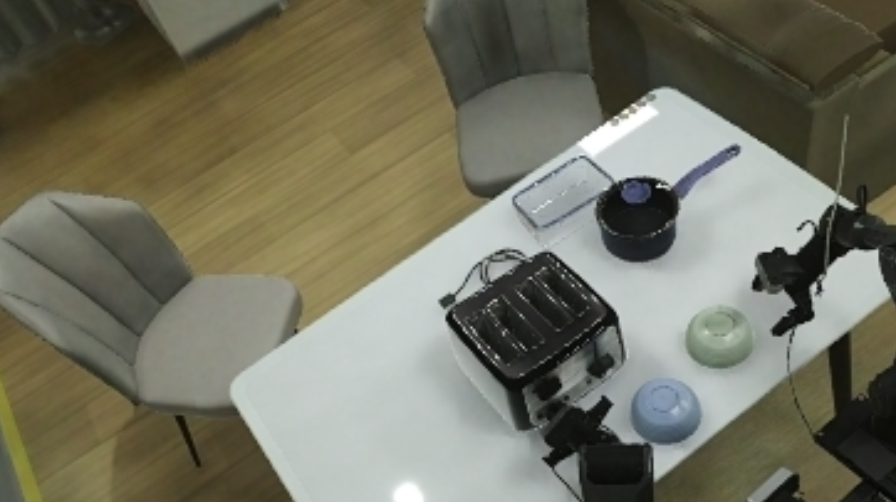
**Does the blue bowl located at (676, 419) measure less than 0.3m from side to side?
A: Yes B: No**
A

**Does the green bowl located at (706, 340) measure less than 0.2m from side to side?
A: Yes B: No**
A

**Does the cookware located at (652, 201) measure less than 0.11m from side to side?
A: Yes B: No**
B

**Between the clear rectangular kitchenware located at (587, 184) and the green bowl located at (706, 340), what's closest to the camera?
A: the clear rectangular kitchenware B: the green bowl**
B

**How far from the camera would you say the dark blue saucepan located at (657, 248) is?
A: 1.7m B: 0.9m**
A

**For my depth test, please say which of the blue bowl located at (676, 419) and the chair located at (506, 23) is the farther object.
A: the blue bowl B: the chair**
B

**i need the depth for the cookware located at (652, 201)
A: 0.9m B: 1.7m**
B

